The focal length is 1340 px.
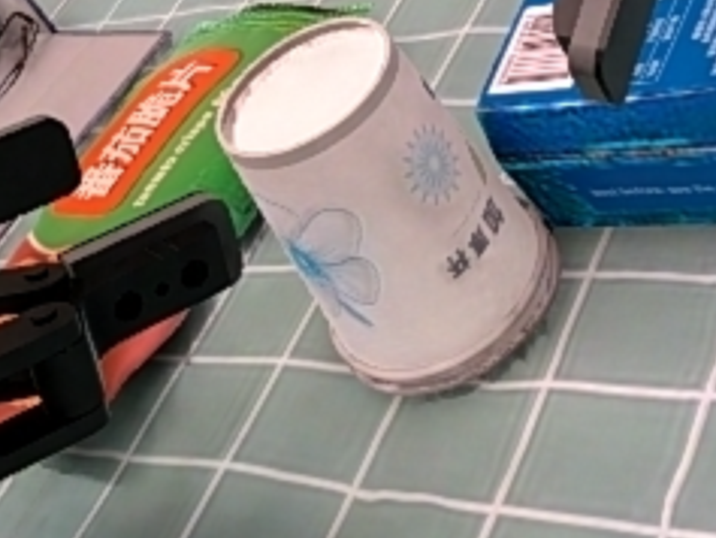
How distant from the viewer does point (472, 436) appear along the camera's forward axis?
1.193ft

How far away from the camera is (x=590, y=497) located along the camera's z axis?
1.085 feet

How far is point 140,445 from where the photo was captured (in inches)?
16.97

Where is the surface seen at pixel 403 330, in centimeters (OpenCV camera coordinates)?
(1.3, 1.7, 36.5)

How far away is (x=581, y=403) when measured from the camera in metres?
0.352

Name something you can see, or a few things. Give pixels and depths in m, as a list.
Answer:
- white paper cup (539, 315): 0.375 m

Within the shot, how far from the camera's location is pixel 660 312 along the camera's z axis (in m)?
0.358

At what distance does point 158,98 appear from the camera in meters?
0.515

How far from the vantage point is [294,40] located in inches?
14.54

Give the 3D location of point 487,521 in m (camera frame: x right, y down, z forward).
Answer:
(0.033, 0.064, 0.342)

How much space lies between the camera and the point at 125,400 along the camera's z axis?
0.451 meters
